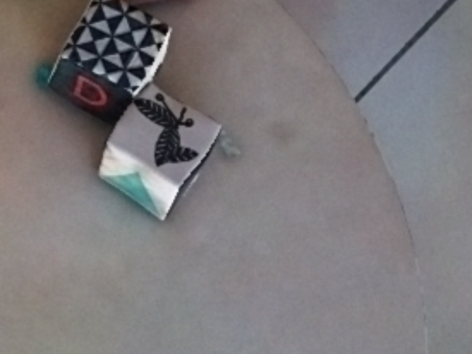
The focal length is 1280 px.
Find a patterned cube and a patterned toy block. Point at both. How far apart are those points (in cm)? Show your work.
Patterned cube: at (145, 162), depth ≈ 112.2 cm
Patterned toy block: at (121, 67), depth ≈ 114.8 cm
Offset in the image plane ≈ 8.6 cm
Depth offset = 114.8 − 112.2 = 2.6 cm
Total distance = √(offset in the image plane² + depth offset²) = √(8.6² + 2.6²) = 9.0 cm
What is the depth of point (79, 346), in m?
1.14
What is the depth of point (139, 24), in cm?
116.8
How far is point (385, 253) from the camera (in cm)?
121.4
